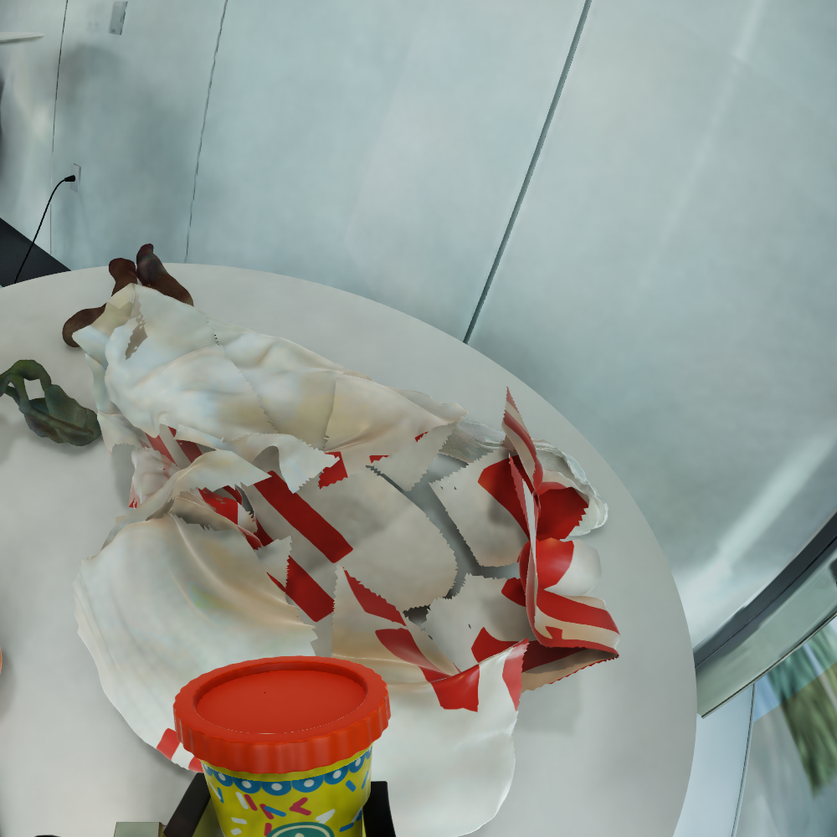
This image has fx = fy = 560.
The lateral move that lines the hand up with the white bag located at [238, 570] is 5.3 cm to the left.
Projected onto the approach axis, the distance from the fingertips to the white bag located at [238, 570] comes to 20.3 cm.
